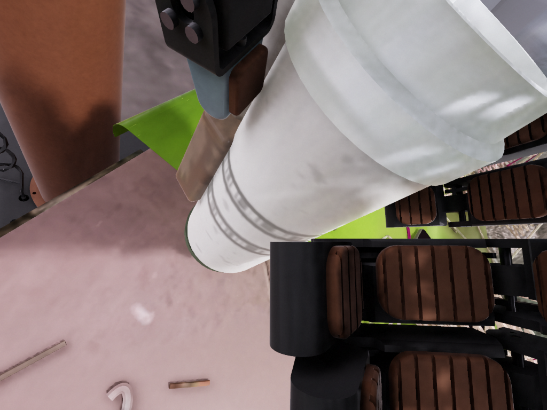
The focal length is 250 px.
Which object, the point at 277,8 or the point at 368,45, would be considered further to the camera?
the point at 277,8

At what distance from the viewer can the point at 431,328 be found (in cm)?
7.1

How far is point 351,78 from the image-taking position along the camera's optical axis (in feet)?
0.198

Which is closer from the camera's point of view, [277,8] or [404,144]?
[404,144]

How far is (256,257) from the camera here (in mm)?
150

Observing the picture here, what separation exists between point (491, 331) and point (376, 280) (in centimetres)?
3.8

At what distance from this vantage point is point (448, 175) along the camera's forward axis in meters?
0.074

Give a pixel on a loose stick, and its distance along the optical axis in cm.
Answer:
(39, 356), 15.9 cm

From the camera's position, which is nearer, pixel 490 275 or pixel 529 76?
pixel 490 275

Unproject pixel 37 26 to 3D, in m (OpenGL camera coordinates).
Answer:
(-0.239, 0.181, -0.257)

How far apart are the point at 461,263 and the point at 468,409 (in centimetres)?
3.1

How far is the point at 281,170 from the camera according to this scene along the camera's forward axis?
0.297 ft

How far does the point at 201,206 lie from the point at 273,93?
0.301ft

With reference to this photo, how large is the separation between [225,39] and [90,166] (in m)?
0.526

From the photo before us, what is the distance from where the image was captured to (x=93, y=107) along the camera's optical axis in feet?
1.207

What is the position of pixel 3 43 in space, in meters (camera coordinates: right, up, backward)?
(-0.287, 0.171, -0.269)

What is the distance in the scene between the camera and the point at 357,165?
0.075m

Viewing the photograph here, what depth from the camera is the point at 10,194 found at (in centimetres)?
57.0
